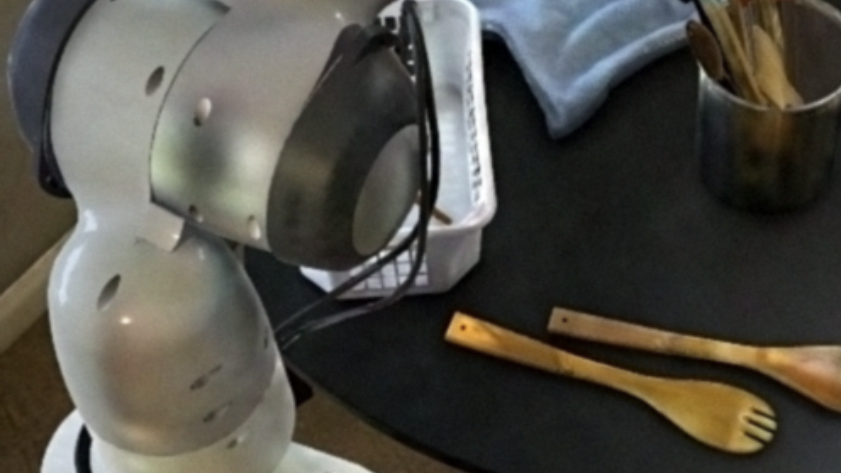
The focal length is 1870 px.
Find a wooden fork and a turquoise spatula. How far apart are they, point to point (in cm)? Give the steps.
Wooden fork: pixel (684, 400), depth ≈ 159.9 cm
Turquoise spatula: pixel (711, 0), depth ≈ 163.0 cm
Difference across the image ≈ 34.7 cm
Depth difference = 163.0 − 159.9 = 3.1 cm
Distance = √(difference across the image² + depth difference²) = √(34.7² + 3.1²) = 34.8 cm
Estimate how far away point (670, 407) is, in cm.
159.7
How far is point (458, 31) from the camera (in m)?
1.77
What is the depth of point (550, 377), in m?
1.63
